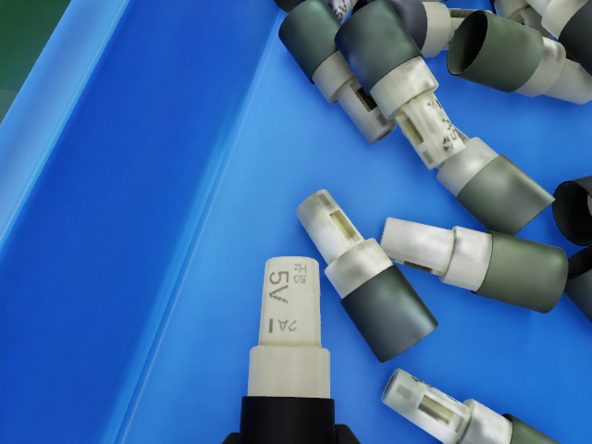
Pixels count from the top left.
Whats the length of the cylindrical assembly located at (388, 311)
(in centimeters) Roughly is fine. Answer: Approximately 6 centimeters.
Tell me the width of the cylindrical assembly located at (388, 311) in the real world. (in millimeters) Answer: Close to 20 millimeters.
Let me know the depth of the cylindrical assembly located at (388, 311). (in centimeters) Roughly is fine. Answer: Roughly 13 centimeters.
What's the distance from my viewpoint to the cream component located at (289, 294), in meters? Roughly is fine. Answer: Looks like 0.11 meters.
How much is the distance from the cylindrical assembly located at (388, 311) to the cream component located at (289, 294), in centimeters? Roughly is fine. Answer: ~4 centimeters
